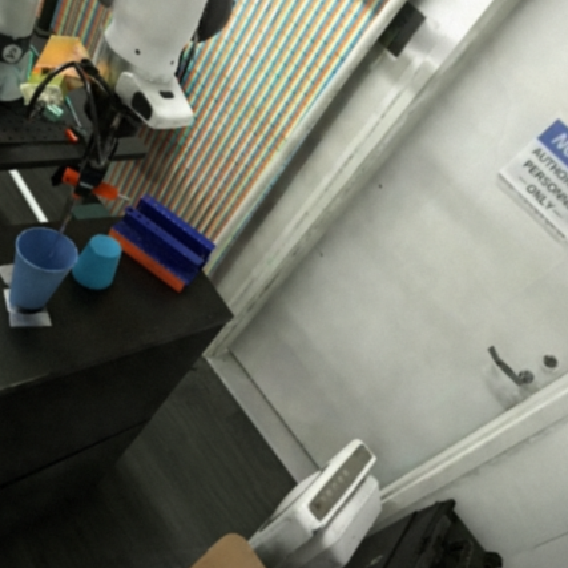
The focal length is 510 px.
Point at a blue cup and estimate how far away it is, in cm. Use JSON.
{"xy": [40, 272], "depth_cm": 77.3}
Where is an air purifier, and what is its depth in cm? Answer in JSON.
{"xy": [305, 532], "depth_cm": 151.8}
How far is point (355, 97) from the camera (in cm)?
162.3
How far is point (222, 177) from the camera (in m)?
1.891
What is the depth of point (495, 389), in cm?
169.3
